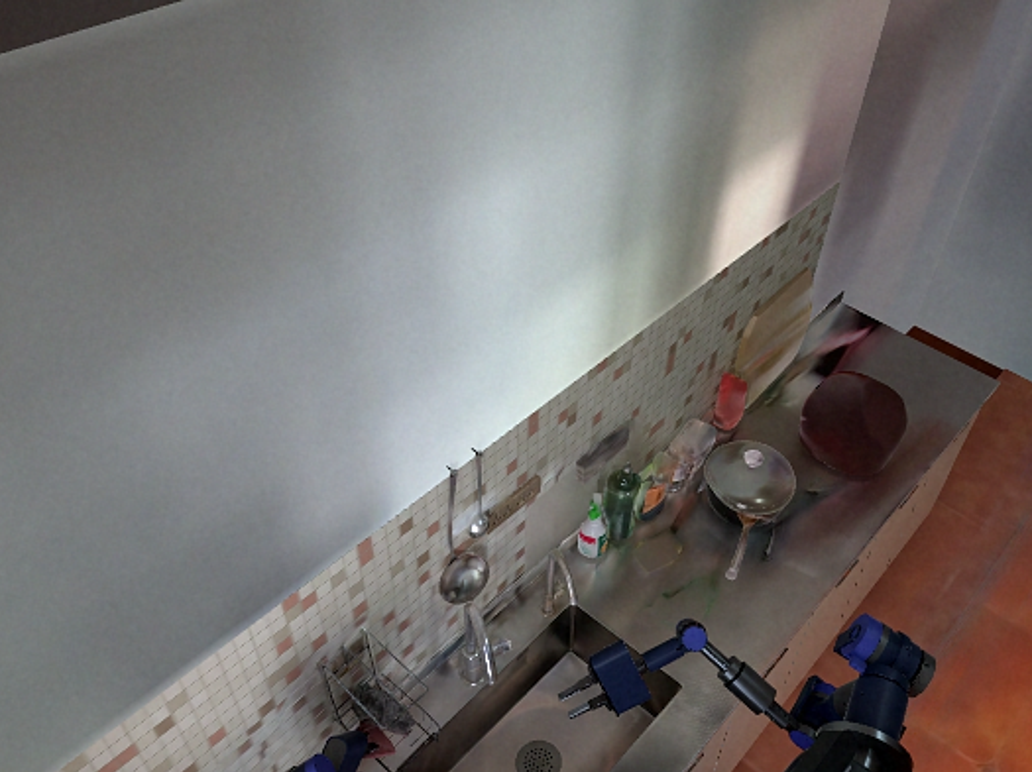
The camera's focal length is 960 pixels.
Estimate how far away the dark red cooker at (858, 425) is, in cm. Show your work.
Physical span ≈ 29.3 cm
Opposite edges: (805, 399), (898, 445)
Span in the image = √((898 - 805)² + (445 - 399)²) = 104 px
Depth = focal length · physical span / span in the image = 960 · 29.3 / 104 = 270.5 cm
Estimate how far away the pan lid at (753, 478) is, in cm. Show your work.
Physical span ≈ 24.5 cm
Opposite edges: (720, 446), (782, 507)
Span in the image = √((782 - 720)² + (507 - 446)²) = 87 px
Depth = focal length · physical span / span in the image = 960 · 24.5 / 87 = 270.3 cm
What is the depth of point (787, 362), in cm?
313.4
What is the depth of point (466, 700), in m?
2.236
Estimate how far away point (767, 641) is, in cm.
240.5
